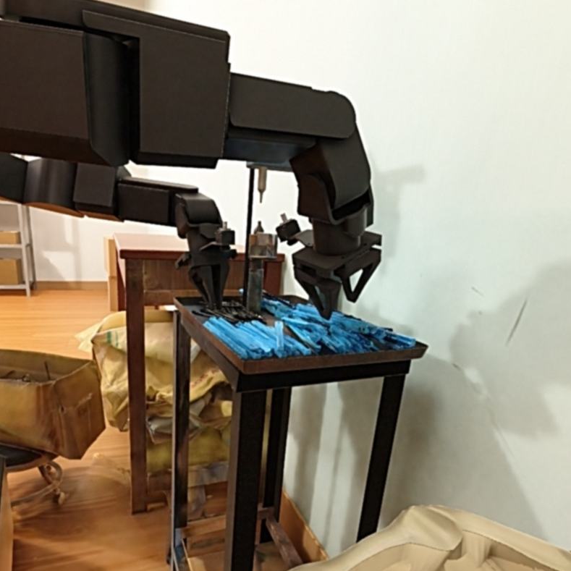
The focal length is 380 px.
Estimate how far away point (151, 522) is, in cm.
109.3
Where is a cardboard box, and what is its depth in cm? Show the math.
Pixel: (1, 408)
Edges: (4, 441), (18, 349)
Size in pixels = √((18 − 4)² + (441 − 349)²) = 93 px
True size ≈ 27.0 cm
Distance from the camera = focal length × true size ÷ size in pixels = 380 × 27.0 ÷ 93 = 110.3 cm
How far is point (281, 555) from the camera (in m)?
0.936
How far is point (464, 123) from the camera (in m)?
0.507
